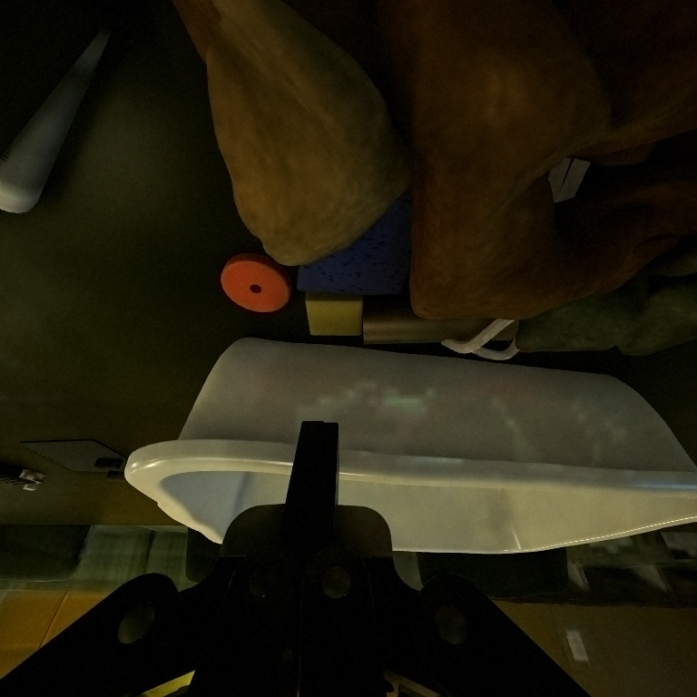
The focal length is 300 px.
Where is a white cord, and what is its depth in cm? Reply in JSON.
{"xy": [464, 345], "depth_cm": 17.2}
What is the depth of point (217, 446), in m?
0.141
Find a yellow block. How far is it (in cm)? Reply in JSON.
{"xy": [349, 319], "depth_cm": 18.2}
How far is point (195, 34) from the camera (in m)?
0.058
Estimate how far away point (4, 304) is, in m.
0.201
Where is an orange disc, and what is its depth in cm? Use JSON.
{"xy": [258, 272], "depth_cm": 16.7}
